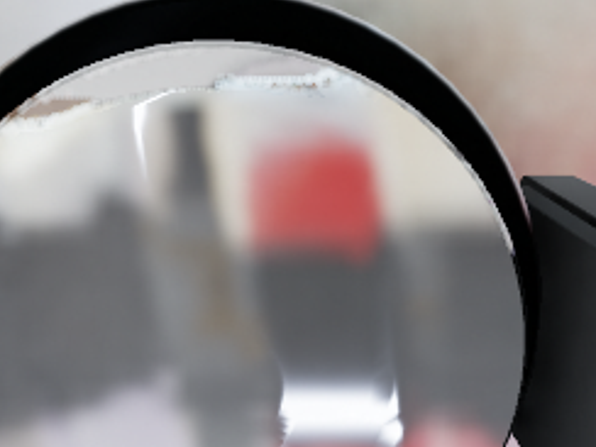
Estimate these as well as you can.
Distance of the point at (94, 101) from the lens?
The point at (94, 101) has a depth from the camera of 0.050 m.
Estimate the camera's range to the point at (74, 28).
The point at (74, 28) has a depth from the camera of 0.062 m.
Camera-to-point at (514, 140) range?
The point at (514, 140) sits 0.125 m from the camera.
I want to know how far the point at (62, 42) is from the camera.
The point at (62, 42) sits 0.061 m from the camera.
